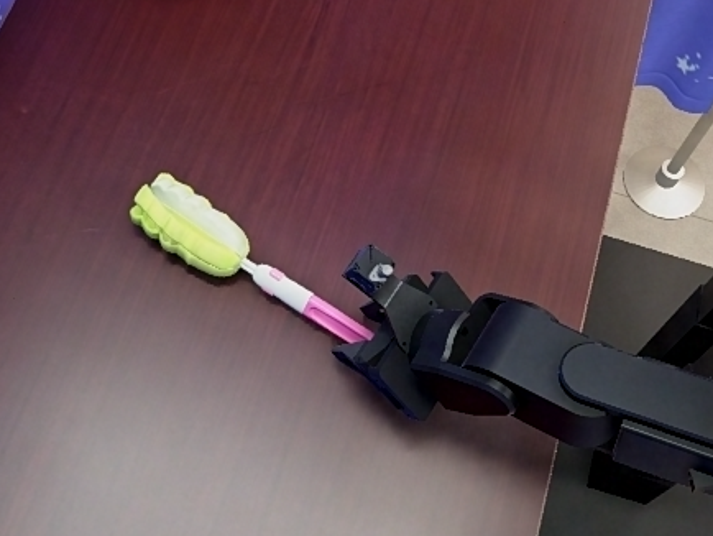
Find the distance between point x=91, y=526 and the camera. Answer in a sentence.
Relative to the camera, point x=91, y=526 sits at a depth of 81.2 centimetres.
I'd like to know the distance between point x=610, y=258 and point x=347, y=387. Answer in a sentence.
The actual distance between point x=610, y=258 and point x=347, y=387 is close to 73.2 centimetres.
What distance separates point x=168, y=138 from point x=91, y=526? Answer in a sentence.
Point x=168, y=138 and point x=91, y=526 sit about 35.4 centimetres from each other.
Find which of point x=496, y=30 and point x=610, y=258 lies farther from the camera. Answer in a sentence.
Checking point x=496, y=30 against point x=610, y=258, the farther from the camera turns out to be point x=610, y=258.
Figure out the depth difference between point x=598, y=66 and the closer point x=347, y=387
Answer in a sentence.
The front-to-back separation from point x=347, y=387 back to point x=598, y=66 is 15.8 centimetres.
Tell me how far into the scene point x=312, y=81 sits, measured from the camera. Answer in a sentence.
The depth of point x=312, y=81 is 99.9 centimetres.
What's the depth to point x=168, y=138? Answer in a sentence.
From the viewpoint of this photo, point x=168, y=138 is 96.1 centimetres away.
